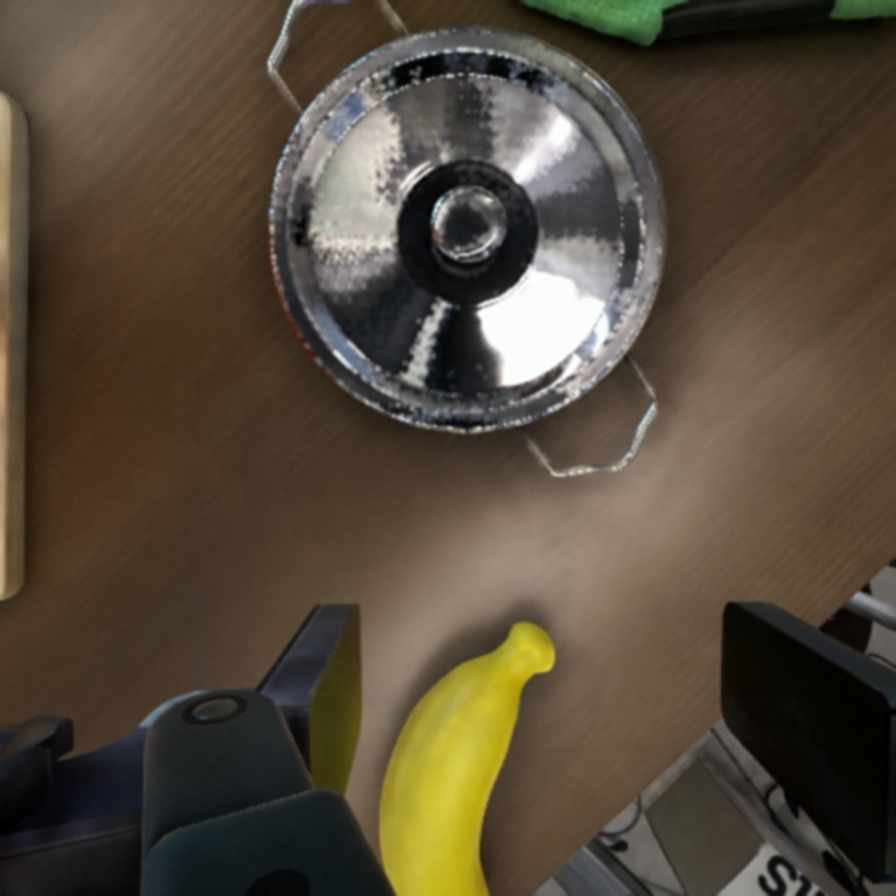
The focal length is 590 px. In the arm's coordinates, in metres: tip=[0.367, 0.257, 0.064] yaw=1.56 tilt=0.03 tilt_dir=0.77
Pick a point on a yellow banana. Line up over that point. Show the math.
Yellow banana: pixel (431, 851)
Spot straight below the gripper: (495, 551)
Gap right in the image ≈ -0.020 m
Gap up in the image ≈ -0.073 m
Image right, in the arm's axes = (cos(yaw), sin(yaw)) = (cos(1.56), sin(1.56)) = (0.011, 1.000)
Image up, in the arm's axes = (-sin(yaw), cos(yaw)) = (-1.000, 0.011)
Move = gap right · image right + gap up · image up = -0.020 · (0.011, 1.000) + (-0.073) · (-1.000, 0.011) = (0.073, -0.021) m
Target = tip + move = (0.367, 0.257) + (0.073, -0.021) = (0.440, 0.236) m
Distance to move = √(0.073² + (-0.021)²) = 0.076 m
Lined up already (within 0.02 m)? 0.076 ≥ 0.02, so no
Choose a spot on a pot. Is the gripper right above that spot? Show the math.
Pot: pixel (571, 471)
Spot straight below the gripper: (495, 551)
Gap right in the image ≈ 0.017 m
Gap up in the image ≈ 0.027 m
Image right, in the arm's axes = (cos(yaw), sin(yaw)) = (cos(1.56), sin(1.56)) = (0.011, 1.000)
Image up, in the arm's axes = (-sin(yaw), cos(yaw)) = (-1.000, 0.011)
Move = gap right · image right + gap up · image up = 0.017 · (0.011, 1.000) + 0.027 · (-1.000, 0.011) = (-0.027, 0.017) m
Target = tip + move = (0.367, 0.257) + (-0.027, 0.017) = (0.340, 0.274) m
Distance to move = √((-0.027)² + 0.017²) = 0.032 m
Lined up (within 0.02 m)? 0.032 ≥ 0.02, so no
